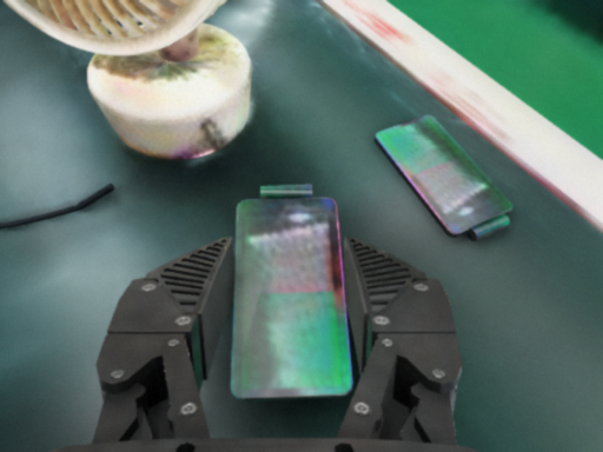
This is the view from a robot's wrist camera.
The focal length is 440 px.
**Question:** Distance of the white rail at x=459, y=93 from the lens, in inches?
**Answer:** about 13.3 inches

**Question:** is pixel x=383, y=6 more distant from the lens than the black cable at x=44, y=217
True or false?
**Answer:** true

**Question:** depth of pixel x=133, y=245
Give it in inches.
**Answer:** about 10.4 inches

